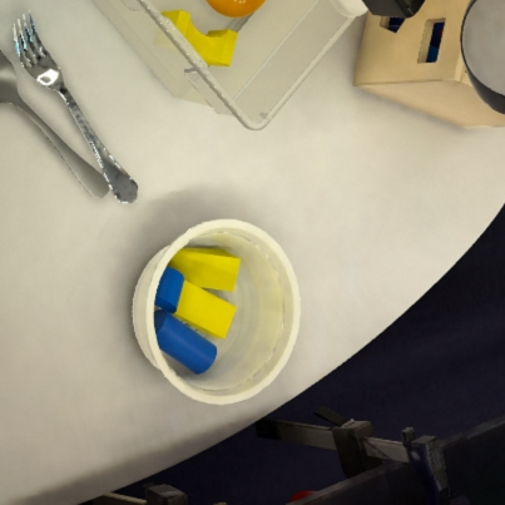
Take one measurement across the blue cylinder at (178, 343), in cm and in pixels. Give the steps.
Real span ≈ 2.9 cm
Edges: (170, 356), (190, 327)
Apparent span = sqrt((190 - 170)^2 + (356 - 327)^2) = 35 px
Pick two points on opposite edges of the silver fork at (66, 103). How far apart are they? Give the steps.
Real span ≈ 17.7 cm
Edges: (18, 26), (128, 202)
Apparent span = sqrt((128 - 18)^2 + (202 - 26)^2) = 208 px
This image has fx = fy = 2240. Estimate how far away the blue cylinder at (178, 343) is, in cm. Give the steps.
Depth = focal length * real span / apparent span = 2240 * 2.9 / 35 = 185.6 cm
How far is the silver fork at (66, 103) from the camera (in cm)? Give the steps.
Depth = focal length * real span / apparent span = 2240 * 17.7 / 208 = 190.6 cm
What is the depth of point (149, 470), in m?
1.877
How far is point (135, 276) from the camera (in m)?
1.867
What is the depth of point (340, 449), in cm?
190.8
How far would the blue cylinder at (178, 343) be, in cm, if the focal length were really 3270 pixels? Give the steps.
Depth = focal length * real span / apparent span = 3270 * 2.9 / 35 = 270.9 cm
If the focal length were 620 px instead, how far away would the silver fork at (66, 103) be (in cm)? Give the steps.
Depth = focal length * real span / apparent span = 620 * 17.7 / 208 = 52.8 cm
